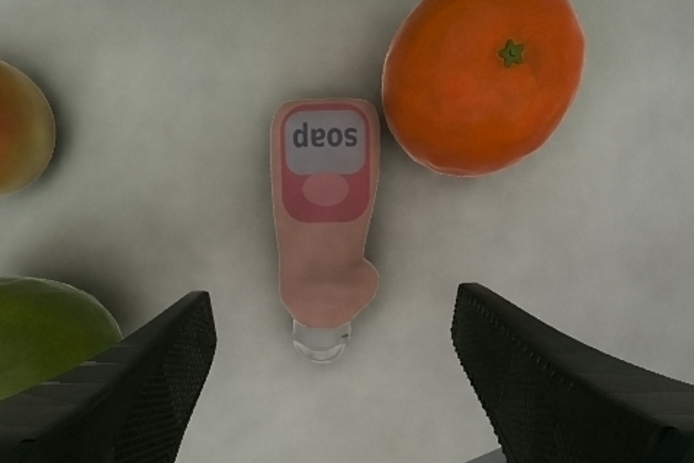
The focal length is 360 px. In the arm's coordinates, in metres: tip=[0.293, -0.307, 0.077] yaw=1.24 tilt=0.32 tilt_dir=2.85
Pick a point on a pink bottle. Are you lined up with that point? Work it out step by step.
Pink bottle: at (328, 222)
Spot straight below the gripper: (332, 284)
Gap right in the picture ≈ -0.001 m
Gap up in the picture ≈ 0.027 m
Picture right, in the arm's axes = (cos(yaw), sin(yaw)) = (cos(1.24), sin(1.24)) = (0.325, 0.946)
Picture up, in the arm's axes = (-sin(yaw), cos(yaw)) = (-0.946, 0.325)
Move = gap right × picture right + gap up × picture up = -0.001 × (0.325, 0.946) + 0.027 × (-0.946, 0.325) = (-0.026, 0.008) m
Target = tip + move = (0.293, -0.307) + (-0.026, 0.008) = (0.267, -0.299) m
Distance to move = √((-0.026)² + 0.008²) = 0.027 m
Lined up (within 0.02 m)? 0.027 ≥ 0.02, so no
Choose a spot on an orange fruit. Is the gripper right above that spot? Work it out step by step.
Orange fruit: at (491, 32)
Spot straight below the gripper: (332, 284)
Gap right in the picture ≈ 0.052 m
Gap up in the picture ≈ 0.088 m
Picture right, in the arm's axes = (cos(yaw), sin(yaw)) = (cos(1.24), sin(1.24)) = (0.325, 0.946)
Picture up, in the arm's axes = (-sin(yaw), cos(yaw)) = (-0.946, 0.325)
Move = gap right × picture right + gap up × picture up = 0.052 × (0.325, 0.946) + 0.088 × (-0.946, 0.325) = (-0.066, 0.078) m
Target = tip + move = (0.293, -0.307) + (-0.066, 0.078) = (0.227, -0.229) m
Distance to move = √((-0.066)² + 0.078²) = 0.102 m
Lined up (within 0.02 m)? 0.102 ≥ 0.02, so no
